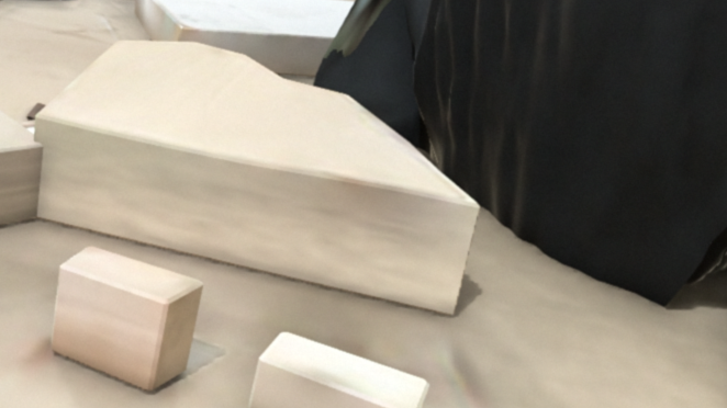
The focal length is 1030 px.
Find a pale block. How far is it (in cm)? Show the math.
Position in the image: (319, 155)
Endpoints: (39, 111), (477, 216)
Apparent size = √((477 - 39)² + (216 - 111)²) = 450 px
True size ≈ 11.7 cm
Distance from the camera = focal length × true size / apparent size = 1030 × 11.7 / 450 = 26.8 cm
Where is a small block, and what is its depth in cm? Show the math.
Position in the image: (152, 328)
Endpoints: (56, 298), (192, 341)
Apparent size = √((192 - 56)² + (341 - 298)²) = 143 px
True size ≈ 3.0 cm
Distance from the camera = focal length × true size / apparent size = 1030 × 3.0 / 143 = 21.6 cm
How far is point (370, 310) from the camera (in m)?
0.266
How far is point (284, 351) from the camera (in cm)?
21.0
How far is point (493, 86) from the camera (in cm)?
32.7
